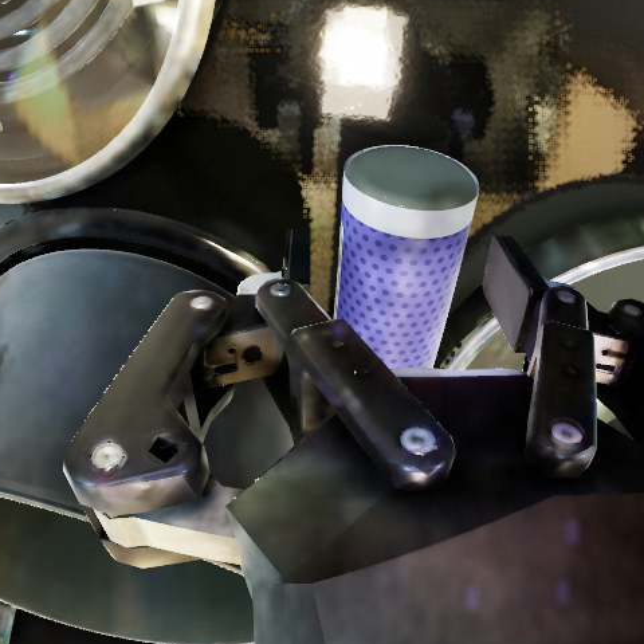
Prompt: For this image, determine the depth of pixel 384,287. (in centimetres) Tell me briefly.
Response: Pixel 384,287 has a depth from the camera of 16.4 cm.

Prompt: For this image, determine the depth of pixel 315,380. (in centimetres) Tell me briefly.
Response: Pixel 315,380 has a depth from the camera of 9.4 cm.

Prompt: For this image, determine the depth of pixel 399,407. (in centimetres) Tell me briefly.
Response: Pixel 399,407 has a depth from the camera of 8.2 cm.

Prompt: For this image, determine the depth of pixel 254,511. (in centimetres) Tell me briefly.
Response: Pixel 254,511 has a depth from the camera of 7.4 cm.

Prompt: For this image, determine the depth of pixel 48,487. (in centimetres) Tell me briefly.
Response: Pixel 48,487 has a depth from the camera of 11.2 cm.

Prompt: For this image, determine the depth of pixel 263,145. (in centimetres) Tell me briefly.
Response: Pixel 263,145 has a depth from the camera of 17.5 cm.

